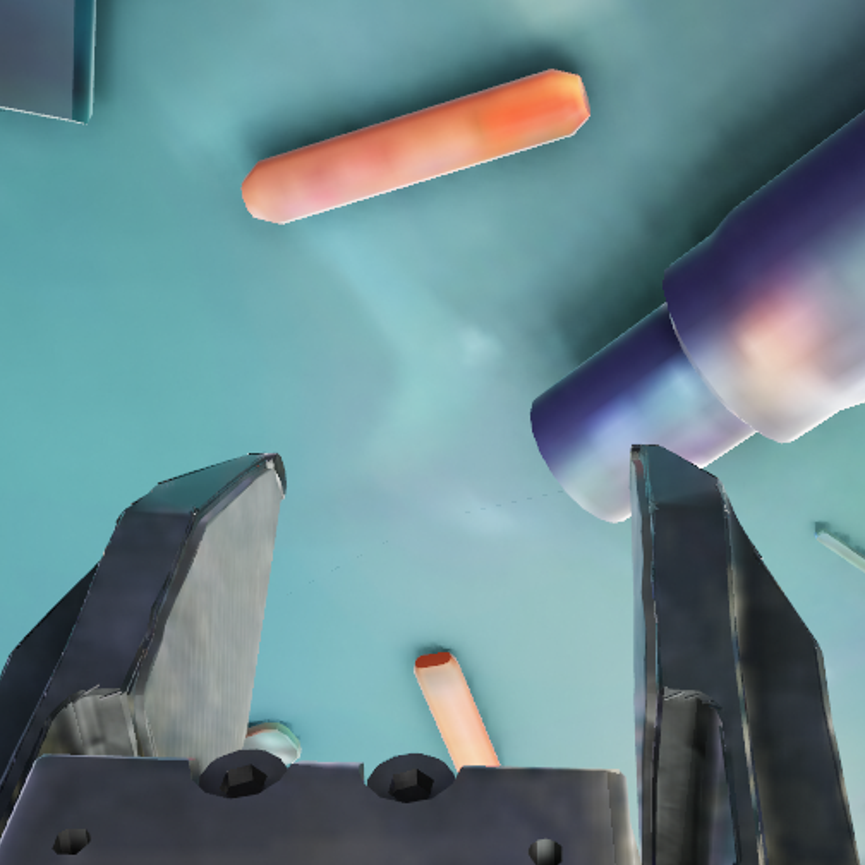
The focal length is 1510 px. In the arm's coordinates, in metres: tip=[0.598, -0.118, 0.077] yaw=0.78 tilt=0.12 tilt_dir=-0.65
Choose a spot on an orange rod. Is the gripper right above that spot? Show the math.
Orange rod: pixel (423, 136)
Where the gripper would land: (475, 217)
Offset right in the picture ≈ -0.005 m
Offset up in the picture ≈ 0.018 m
Picture right, in the arm's axes = (cos(yaw), sin(yaw)) = (cos(0.78), sin(0.78)) = (0.711, 0.703)
Picture up, in the arm's axes = (-sin(yaw), cos(yaw)) = (-0.703, 0.711)
Move = offset right × picture right + offset up × picture up = -0.005 × (0.711, 0.703) + 0.018 × (-0.703, 0.711) = (-0.016, 0.009) m
Goal = tip + move = (0.598, -0.118) + (-0.016, 0.009) = (0.582, -0.109) m
Distance to move = √((-0.016)² + 0.009²) = 0.018 m
Lined up (within 0.02 m)? 0.018 < 0.02, so yes
